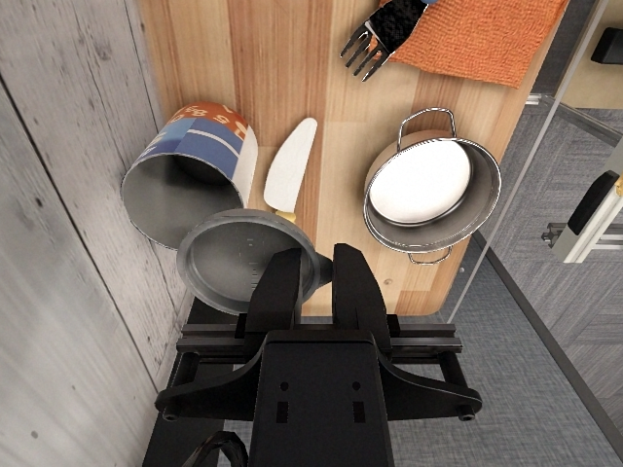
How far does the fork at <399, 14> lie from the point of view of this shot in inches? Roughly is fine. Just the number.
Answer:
7
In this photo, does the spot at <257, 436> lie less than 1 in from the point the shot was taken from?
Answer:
No
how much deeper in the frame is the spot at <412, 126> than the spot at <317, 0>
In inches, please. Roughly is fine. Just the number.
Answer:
2
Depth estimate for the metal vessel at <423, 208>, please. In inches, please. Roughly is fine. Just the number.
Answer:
11
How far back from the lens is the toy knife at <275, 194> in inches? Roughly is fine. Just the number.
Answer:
10
